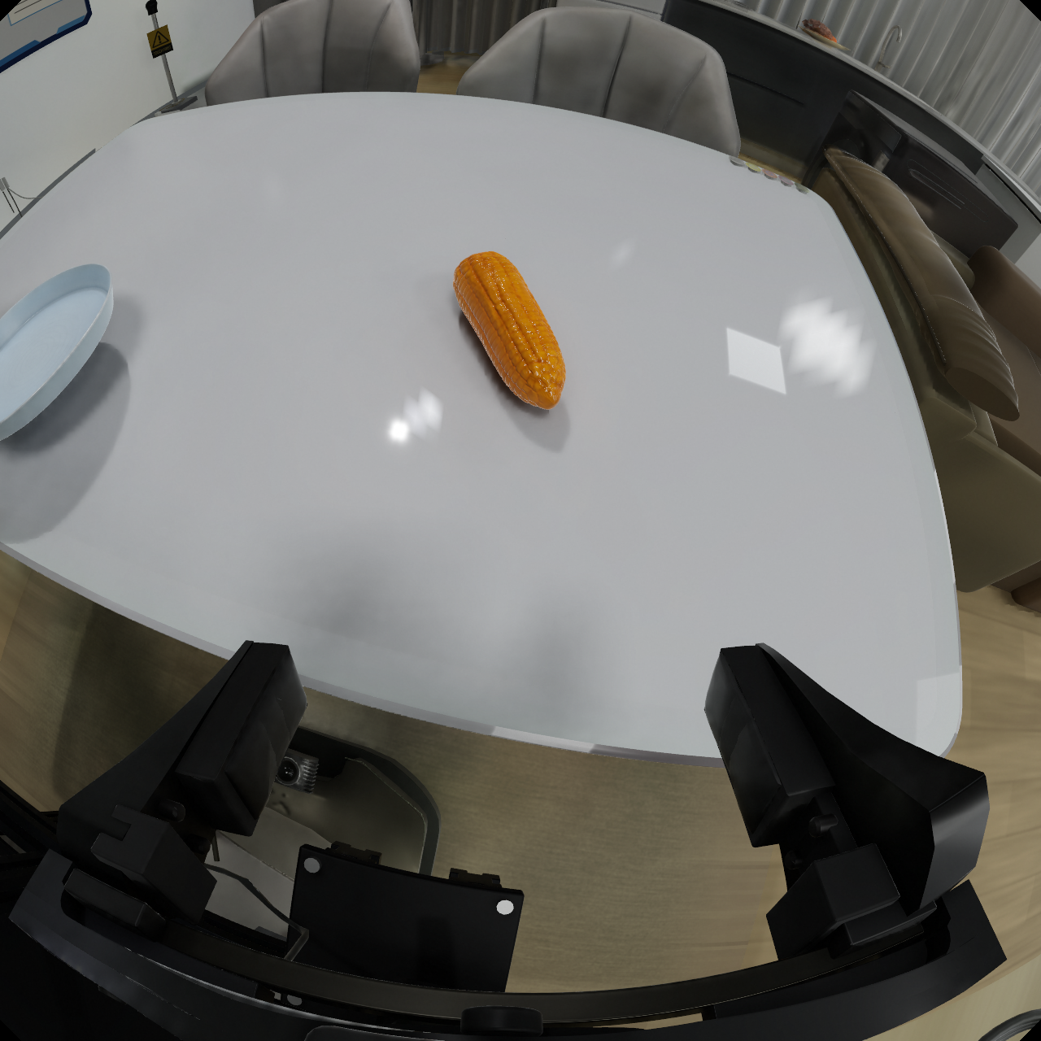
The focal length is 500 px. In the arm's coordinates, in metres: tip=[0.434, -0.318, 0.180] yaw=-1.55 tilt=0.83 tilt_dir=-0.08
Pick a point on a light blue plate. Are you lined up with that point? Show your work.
Light blue plate: at (32, 376)
Where the gripper would land, going straight down: (482, 708)
Offset right in the image: about -0.345 m
Offset up in the image: about 0.181 m
Image right, in the arm's axes = (cos(yaw), sin(yaw)) = (cos(-1.55), sin(-1.55)) = (0.021, -1.000)
Image up, in the arm's axes = (-sin(yaw), cos(yaw)) = (1.000, 0.021)
Move = offset right * image right + offset up * image up = -0.345 * (0.021, -1.000) + 0.181 * (1.000, 0.021) = (0.174, 0.349) m
Goal = tip + move = (0.434, -0.318) + (0.174, 0.349) = (0.608, 0.031) m
Length of the move = sqrt(0.174^2 + 0.349^2) = 0.390 m
Lined up (within 0.02 m)? 0.390 >= 0.02, so no
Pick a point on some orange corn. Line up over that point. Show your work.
Orange corn: at (535, 349)
Where the gripper would land, going straight down: (482, 708)
Offset right in the image: about 0.024 m
Offset up in the image: about 0.193 m
Image right, in the arm's axes = (cos(yaw), sin(yaw)) = (cos(-1.55), sin(-1.55)) = (0.021, -1.000)
Image up, in the arm's axes = (-sin(yaw), cos(yaw)) = (1.000, 0.021)
Move = offset right * image right + offset up * image up = 0.024 * (0.021, -1.000) + 0.193 * (1.000, 0.021) = (0.194, -0.020) m
Goal = tip + move = (0.434, -0.318) + (0.194, -0.020) = (0.628, -0.338) m
Length of the move = sqrt(0.194^2 + (-0.020)^2) = 0.195 m
Already lined up (within 0.02 m)? 0.195 >= 0.02, so no
